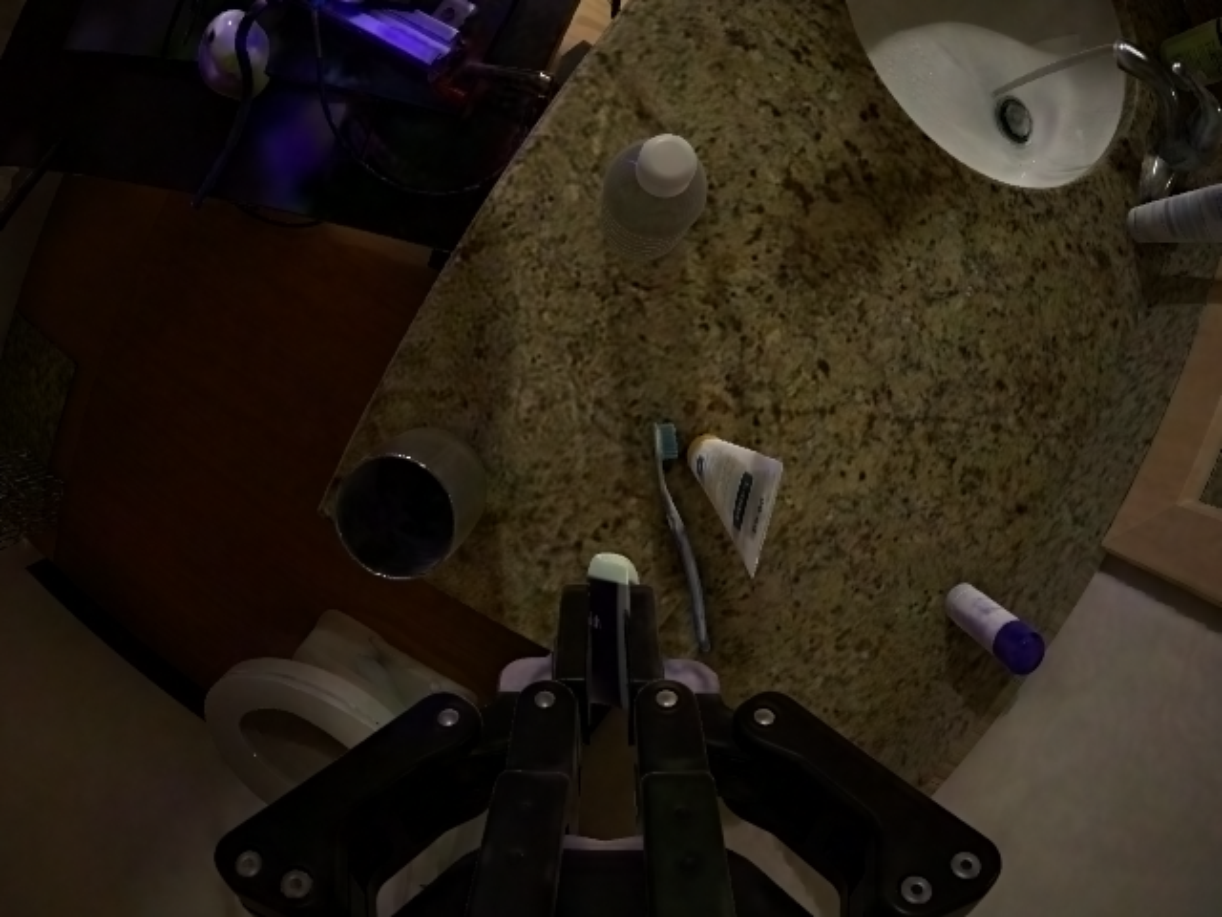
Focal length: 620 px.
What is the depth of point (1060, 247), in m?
0.431
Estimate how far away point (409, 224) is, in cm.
53.0
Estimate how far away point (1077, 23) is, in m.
0.463
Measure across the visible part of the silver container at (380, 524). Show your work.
Real size: about 7.5 cm
Edges: (365, 456), (456, 547)
Size in pixels = sqrt((456 - 365)^2 + (547 - 456)^2) = 129 px
